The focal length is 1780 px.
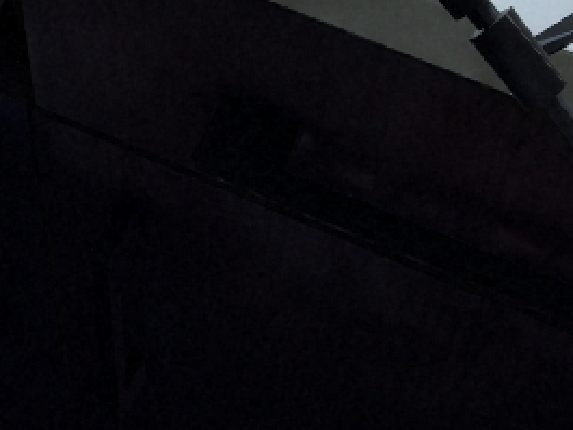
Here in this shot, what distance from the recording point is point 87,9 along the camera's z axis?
71.0 centimetres

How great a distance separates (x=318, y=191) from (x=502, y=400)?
202mm

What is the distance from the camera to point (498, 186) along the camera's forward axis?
2.277 feet

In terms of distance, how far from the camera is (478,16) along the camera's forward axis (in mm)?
352

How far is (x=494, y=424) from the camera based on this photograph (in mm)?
879

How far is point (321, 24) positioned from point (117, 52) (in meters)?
0.115

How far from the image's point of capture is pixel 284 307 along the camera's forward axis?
86.8cm

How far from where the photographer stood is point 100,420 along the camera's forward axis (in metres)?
1.132

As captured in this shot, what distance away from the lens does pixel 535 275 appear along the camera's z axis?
27.05 inches

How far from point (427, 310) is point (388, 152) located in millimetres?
121

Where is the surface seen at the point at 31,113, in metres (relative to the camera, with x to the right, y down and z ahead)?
(-0.118, -0.047, 0.814)

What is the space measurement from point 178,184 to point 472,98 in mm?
195

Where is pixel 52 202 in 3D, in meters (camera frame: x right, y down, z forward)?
(-0.116, -0.006, 0.878)

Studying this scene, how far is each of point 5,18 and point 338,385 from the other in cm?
26.1

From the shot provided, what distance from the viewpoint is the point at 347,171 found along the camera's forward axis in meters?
0.734

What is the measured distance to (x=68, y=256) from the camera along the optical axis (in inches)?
36.54

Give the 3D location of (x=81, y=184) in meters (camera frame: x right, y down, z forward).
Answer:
(-0.098, -0.014, 0.847)
